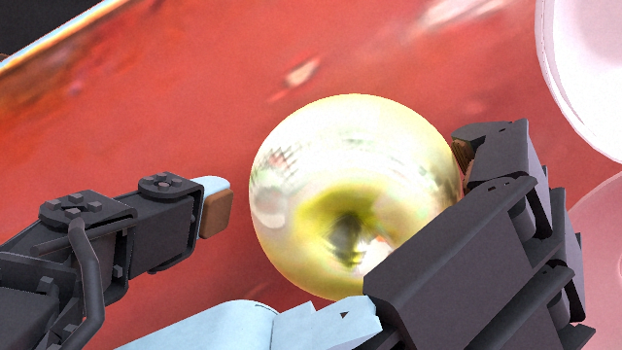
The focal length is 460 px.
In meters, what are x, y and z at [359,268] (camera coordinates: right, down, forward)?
(0.018, 0.035, 0.169)

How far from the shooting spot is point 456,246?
0.101m

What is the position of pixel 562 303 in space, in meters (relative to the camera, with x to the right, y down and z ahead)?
(0.065, 0.034, 0.119)

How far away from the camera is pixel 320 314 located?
0.101 meters

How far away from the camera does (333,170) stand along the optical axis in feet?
0.512

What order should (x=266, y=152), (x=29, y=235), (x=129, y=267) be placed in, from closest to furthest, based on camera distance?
(x=29, y=235), (x=129, y=267), (x=266, y=152)

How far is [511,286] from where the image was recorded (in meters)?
0.107

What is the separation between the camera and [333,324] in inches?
3.73

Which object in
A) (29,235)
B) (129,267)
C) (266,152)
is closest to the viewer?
(29,235)

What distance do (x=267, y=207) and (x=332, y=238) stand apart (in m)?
0.027

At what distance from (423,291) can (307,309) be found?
0.027 metres

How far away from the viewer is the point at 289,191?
0.162m

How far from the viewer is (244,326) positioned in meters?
0.102

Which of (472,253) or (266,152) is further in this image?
(266,152)

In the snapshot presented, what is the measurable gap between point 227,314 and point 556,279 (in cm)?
8.2

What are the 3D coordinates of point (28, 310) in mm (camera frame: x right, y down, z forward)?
(-62, 30, 101)

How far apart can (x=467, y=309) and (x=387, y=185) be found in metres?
0.061

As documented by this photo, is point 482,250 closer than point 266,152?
Yes

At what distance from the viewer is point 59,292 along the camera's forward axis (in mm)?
112

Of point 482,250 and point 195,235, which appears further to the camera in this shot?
point 195,235

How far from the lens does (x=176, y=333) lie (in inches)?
4.27

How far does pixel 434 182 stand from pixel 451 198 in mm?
11

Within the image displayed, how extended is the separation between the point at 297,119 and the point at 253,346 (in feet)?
0.326
